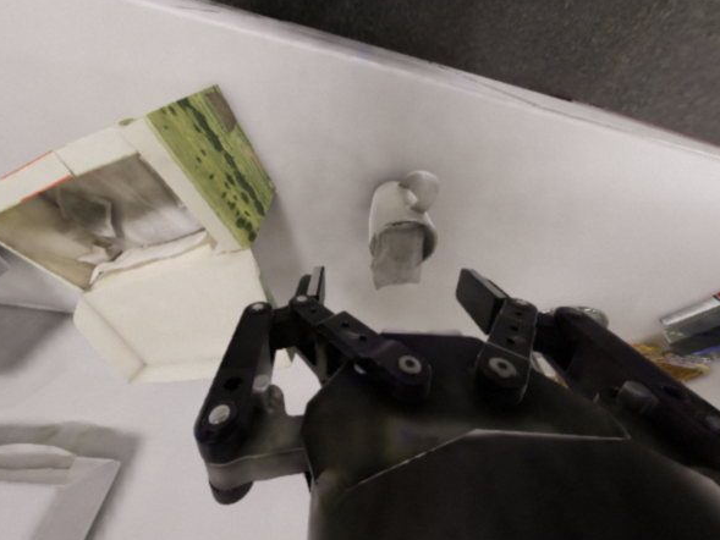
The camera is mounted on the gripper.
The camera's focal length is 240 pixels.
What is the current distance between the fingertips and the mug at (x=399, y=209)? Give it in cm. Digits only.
10
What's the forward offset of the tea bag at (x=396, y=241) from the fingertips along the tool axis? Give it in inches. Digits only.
3
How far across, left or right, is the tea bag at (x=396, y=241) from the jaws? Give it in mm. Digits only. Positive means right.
+24
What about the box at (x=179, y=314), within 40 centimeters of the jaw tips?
Yes.
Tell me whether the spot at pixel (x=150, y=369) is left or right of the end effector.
left
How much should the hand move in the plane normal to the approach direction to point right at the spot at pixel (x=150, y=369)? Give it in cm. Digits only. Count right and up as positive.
[-30, -21]
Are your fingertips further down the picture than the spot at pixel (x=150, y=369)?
No.
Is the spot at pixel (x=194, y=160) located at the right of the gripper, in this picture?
No.
